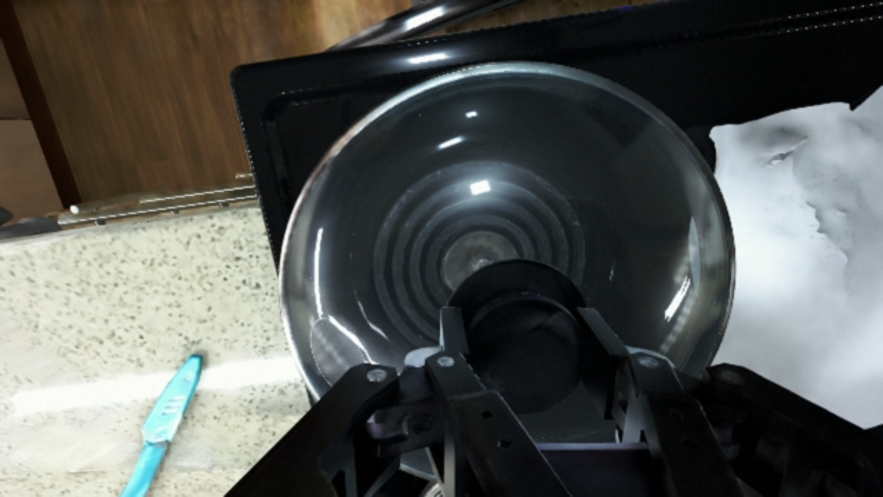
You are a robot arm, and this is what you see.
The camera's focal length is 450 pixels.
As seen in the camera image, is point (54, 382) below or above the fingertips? Below
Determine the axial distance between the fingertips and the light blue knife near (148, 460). Approx. 19.3 cm
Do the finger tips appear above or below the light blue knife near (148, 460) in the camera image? Above
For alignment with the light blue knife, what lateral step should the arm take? 28.8 cm left
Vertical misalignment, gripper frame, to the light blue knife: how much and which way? 21.7 cm down
